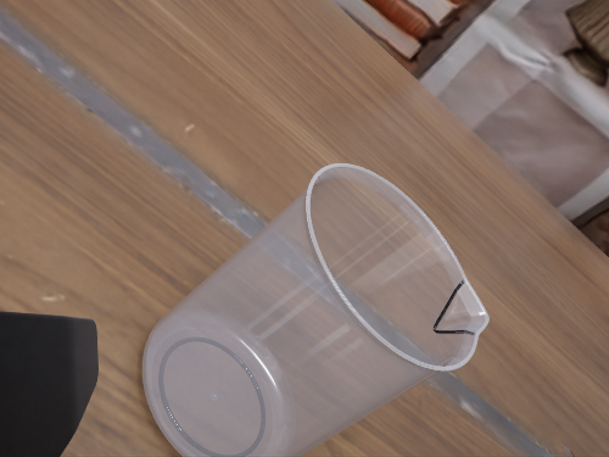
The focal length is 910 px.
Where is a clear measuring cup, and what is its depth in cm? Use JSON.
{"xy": [229, 367], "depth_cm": 28.0}
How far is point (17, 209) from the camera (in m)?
0.320
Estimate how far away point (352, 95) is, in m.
0.564
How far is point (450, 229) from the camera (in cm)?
54.8
